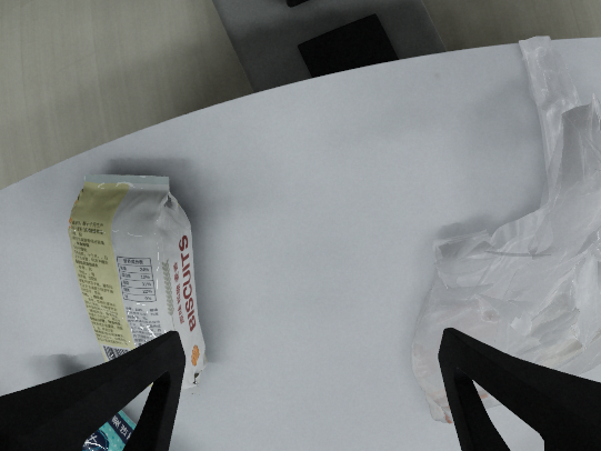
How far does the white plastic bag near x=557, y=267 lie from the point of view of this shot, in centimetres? 18.2
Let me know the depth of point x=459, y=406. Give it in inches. 3.6
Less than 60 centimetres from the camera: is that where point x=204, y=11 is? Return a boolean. False
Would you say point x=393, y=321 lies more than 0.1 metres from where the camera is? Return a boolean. True
